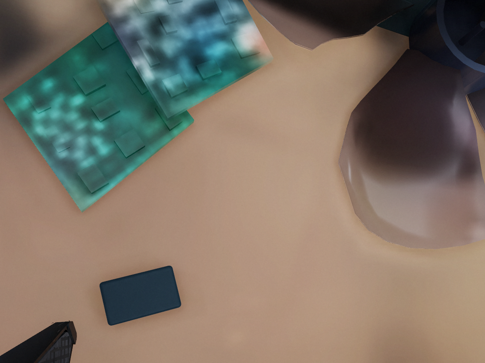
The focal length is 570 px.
To reach the green circuit board at pixel x=83, y=96, the hand has to go left.
Relative to my fingers, the small dark blue block is on my left.
Centering the tool tip on the point at x=240, y=12 calls for a sideways translation of 1.6cm left.
The point at x=456, y=218 lies roughly 8.5cm from the fingertips.
